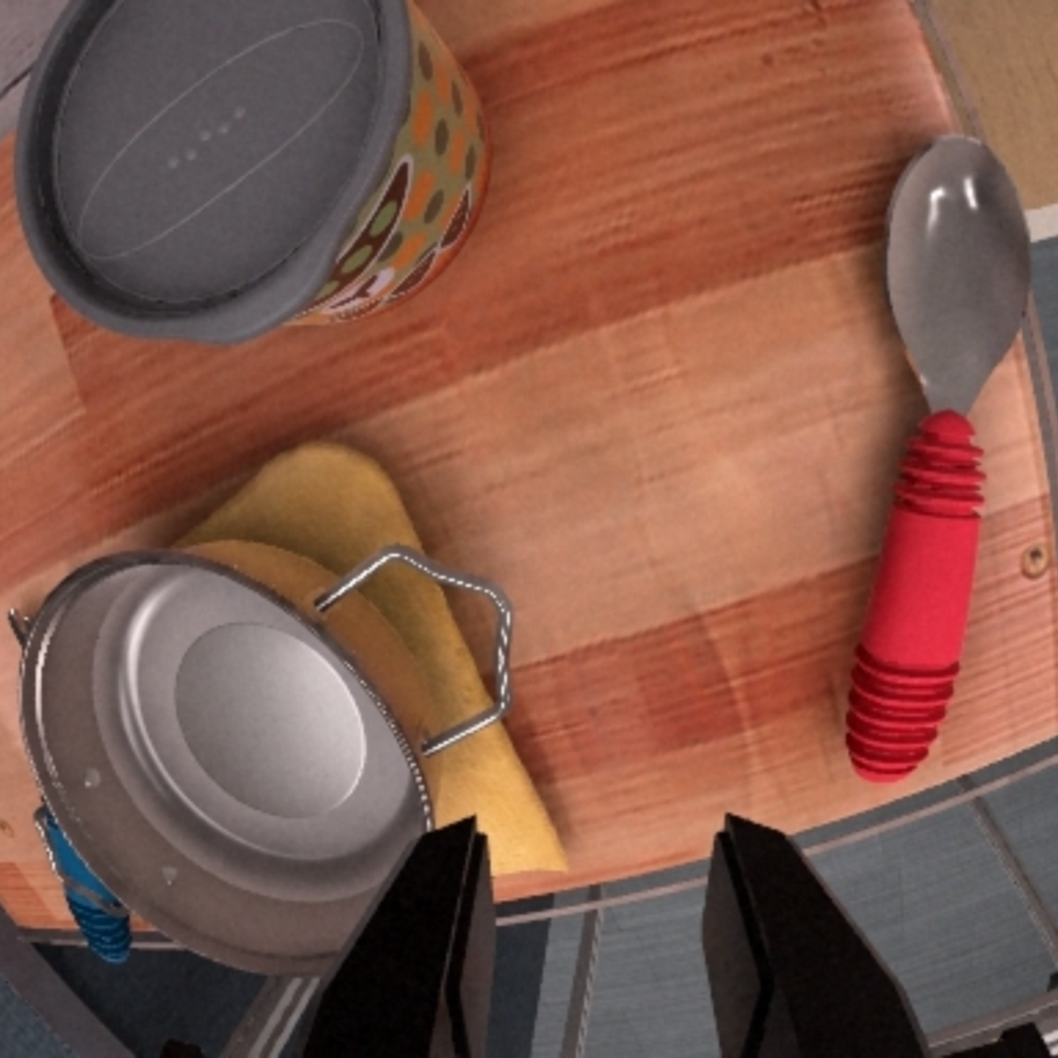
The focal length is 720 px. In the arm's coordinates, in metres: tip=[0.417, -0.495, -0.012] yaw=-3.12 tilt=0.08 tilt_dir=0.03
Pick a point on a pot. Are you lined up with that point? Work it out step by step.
Pot: pixel (144, 742)
Going straight down, the gripper lands at: (613, 674)
Offset right in the picture ≈ -0.120 m
Offset up in the picture ≈ -0.021 m
Picture right, in the arm's axes = (cos(yaw), sin(yaw)) = (cos(-3.12), sin(-3.12)) = (-1.000, -0.022)
Picture up, in the arm's axes = (-sin(yaw), cos(yaw)) = (0.022, -1.000)
Move = offset right × picture right + offset up × picture up = -0.120 × (-1.000, -0.022) + (-0.021) × (0.022, -1.000) = (0.120, 0.024) m
Goal = tip + move = (0.417, -0.495) + (0.120, 0.024) = (0.537, -0.471) m
Distance to move = √(0.120² + 0.024²) = 0.122 m
Lined up (within 0.02 m)? 0.122 ≥ 0.02, so no
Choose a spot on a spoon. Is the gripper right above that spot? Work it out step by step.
Spoon: pixel (916, 599)
Going straight down, the gripper lands at: (613, 674)
Offset right in the picture ≈ 0.061 m
Offset up in the picture ≈ 0.026 m
Picture right, in the arm's axes = (cos(yaw), sin(yaw)) = (cos(-3.12), sin(-3.12)) = (-1.000, -0.022)
Picture up, in the arm's axes = (-sin(yaw), cos(yaw)) = (0.022, -1.000)
Move = offset right × picture right + offset up × picture up = 0.061 × (-1.000, -0.022) + 0.026 × (0.022, -1.000) = (-0.060, -0.027) m
Goal = tip + move = (0.417, -0.495) + (-0.060, -0.027) = (0.357, -0.522) m
Distance to move = √((-0.060)² + (-0.027)²) = 0.066 m
Lined up (within 0.02 m)? 0.066 ≥ 0.02, so no
